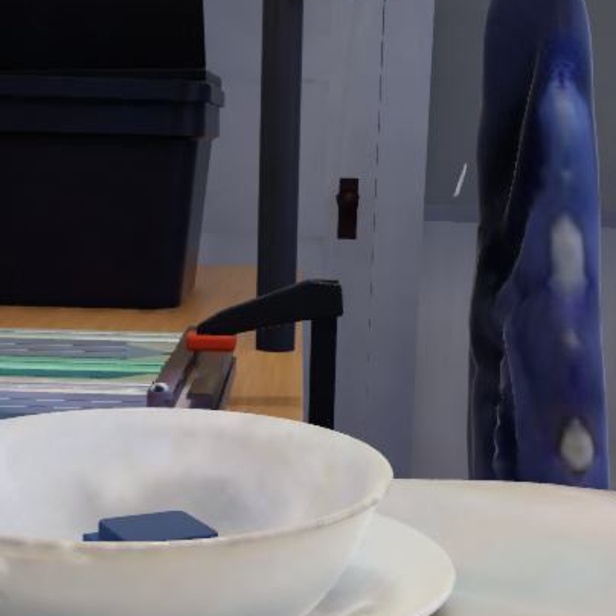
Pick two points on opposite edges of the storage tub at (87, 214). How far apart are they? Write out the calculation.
Physical span ≈ 23.9 cm
Opposite edges: (5, 306), (12, 74)
Span in pixels = √((12 − 5)² + (306 − 74)²) = 232 px
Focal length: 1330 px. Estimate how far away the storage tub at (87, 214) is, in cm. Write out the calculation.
Distance from the camera = focal length × physical span / span in pixels = 1330 × 23.9 / 232 = 137.0 cm
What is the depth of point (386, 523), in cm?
42.5
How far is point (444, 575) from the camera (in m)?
0.371
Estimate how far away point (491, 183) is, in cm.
76.6
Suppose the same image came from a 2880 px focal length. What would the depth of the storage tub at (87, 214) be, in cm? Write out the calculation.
Distance from the camera = focal length × physical span / span in pixels = 2880 × 23.9 / 232 = 296.7 cm
